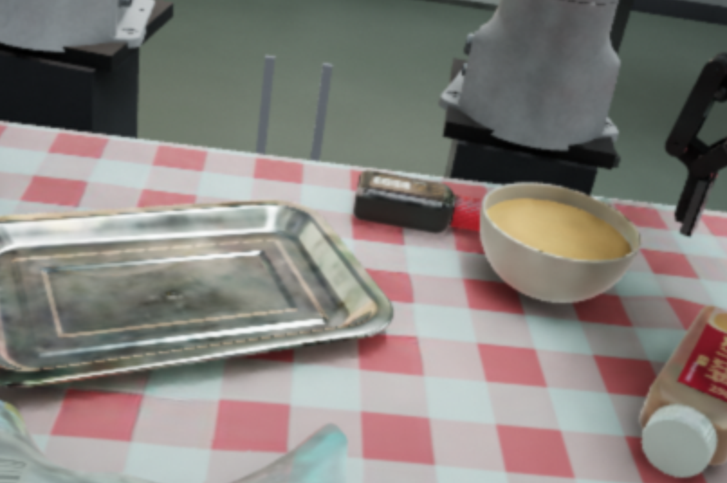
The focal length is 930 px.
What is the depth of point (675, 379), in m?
0.554
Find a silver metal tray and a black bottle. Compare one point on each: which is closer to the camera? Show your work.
Silver metal tray: at (100, 260), depth ≈ 61.6 cm
Black bottle: at (401, 197), depth ≈ 71.8 cm
Depths: 61.6 < 71.8
Closer to the camera: silver metal tray
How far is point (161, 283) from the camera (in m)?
0.607
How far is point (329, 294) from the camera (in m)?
0.630
